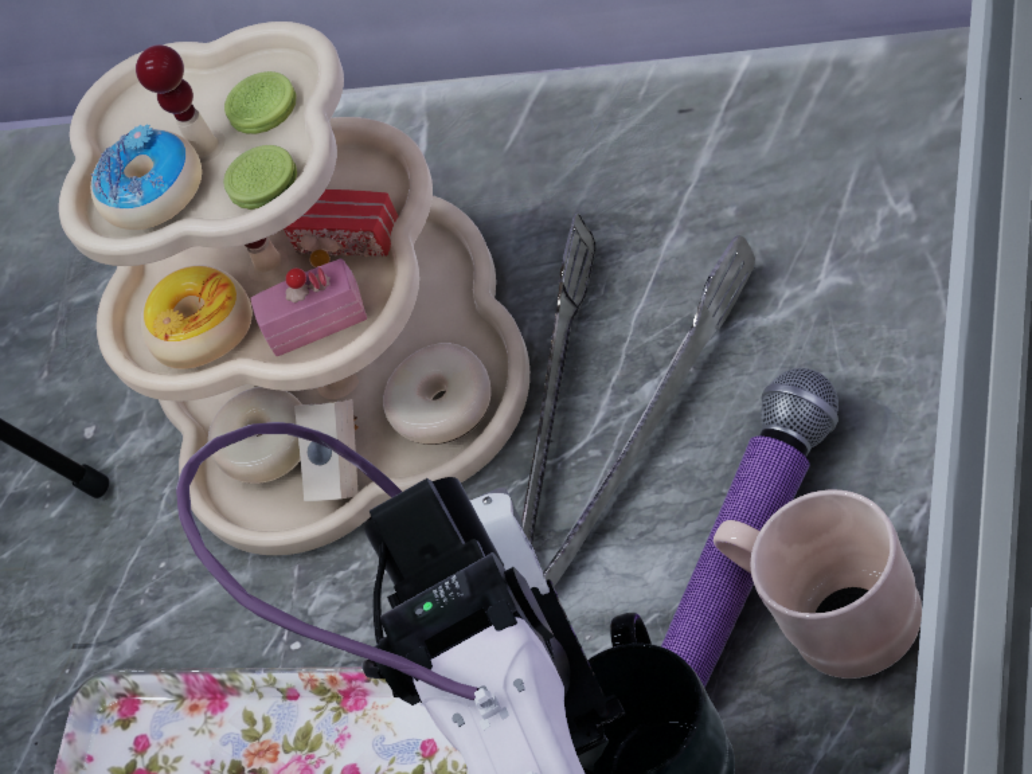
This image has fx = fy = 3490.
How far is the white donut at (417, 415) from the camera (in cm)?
231.6
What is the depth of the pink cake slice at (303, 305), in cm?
228.3
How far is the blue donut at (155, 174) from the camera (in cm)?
217.4
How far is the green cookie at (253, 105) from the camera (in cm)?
218.1
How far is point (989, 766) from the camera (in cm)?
108.9
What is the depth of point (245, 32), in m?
2.236
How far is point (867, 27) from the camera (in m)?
2.449
